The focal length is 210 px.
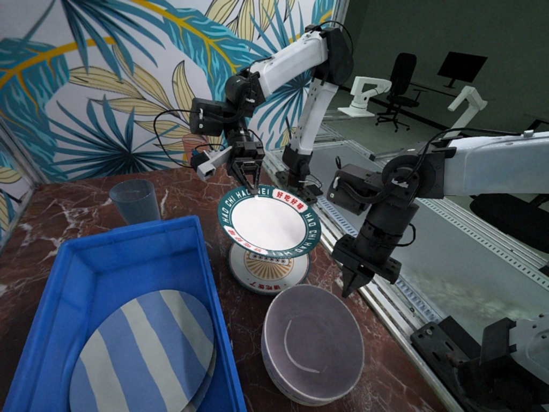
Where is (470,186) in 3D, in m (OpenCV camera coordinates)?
(0.211, -0.021, 0.223)

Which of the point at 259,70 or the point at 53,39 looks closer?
the point at 259,70

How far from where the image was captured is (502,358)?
0.889 ft

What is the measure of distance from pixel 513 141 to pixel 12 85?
979 mm

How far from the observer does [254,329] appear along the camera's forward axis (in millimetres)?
401

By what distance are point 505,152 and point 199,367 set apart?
0.481 metres

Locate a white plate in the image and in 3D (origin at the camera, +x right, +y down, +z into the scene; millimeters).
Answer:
[251, 222], at (-44, 31, 394)

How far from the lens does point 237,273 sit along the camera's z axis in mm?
464

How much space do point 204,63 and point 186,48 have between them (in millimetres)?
58

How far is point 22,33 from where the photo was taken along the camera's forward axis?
0.482 meters

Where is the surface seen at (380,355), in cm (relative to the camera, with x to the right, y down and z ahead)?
(20.0, 28.1, 39.2)

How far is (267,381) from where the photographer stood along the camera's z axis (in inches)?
13.57

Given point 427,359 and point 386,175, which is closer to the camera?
point 386,175

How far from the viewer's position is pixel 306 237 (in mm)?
391

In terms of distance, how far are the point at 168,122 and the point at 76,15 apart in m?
0.298

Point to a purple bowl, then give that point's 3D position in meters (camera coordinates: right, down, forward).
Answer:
(333, 356), at (0.097, 0.249, 0.344)

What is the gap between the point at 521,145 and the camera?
19.1 cm

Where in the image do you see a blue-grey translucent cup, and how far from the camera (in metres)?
(140, 191), 0.498 metres

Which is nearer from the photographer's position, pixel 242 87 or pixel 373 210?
pixel 373 210

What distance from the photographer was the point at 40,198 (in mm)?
589
